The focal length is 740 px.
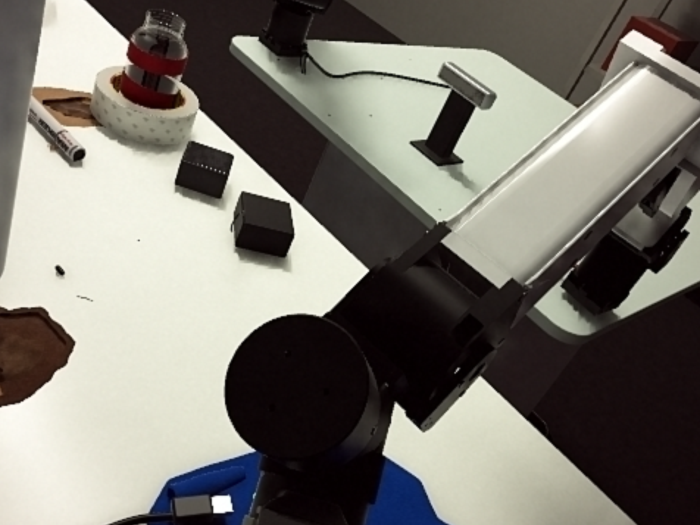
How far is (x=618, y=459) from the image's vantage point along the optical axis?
192.3cm

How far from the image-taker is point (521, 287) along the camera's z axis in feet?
1.242

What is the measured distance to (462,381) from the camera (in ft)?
1.220

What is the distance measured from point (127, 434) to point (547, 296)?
1.713 ft

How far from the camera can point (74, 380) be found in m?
0.512

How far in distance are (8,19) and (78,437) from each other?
0.259m

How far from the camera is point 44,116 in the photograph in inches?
28.82

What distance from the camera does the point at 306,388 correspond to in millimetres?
307

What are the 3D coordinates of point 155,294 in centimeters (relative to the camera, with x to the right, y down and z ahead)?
(-16.2, 2.7, 61.2)

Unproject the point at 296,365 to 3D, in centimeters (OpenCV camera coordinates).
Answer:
(-2.3, 4.3, 31.2)

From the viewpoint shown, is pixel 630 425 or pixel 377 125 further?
pixel 630 425

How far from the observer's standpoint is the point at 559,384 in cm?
208.7

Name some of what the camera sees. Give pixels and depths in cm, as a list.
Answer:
- bottle (159,34): 75.7 cm
- marker pen (65,143): 71.2 cm
- black box (200,175): 74.4 cm
- usb cable (187,505): 44.0 cm
- white patterned tape roll (108,102): 77.3 cm

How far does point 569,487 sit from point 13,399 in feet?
1.429

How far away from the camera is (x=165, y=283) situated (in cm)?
62.9

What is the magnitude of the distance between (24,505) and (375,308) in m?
0.240

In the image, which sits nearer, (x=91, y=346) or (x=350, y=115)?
(x=91, y=346)

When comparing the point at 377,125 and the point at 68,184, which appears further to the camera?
the point at 377,125
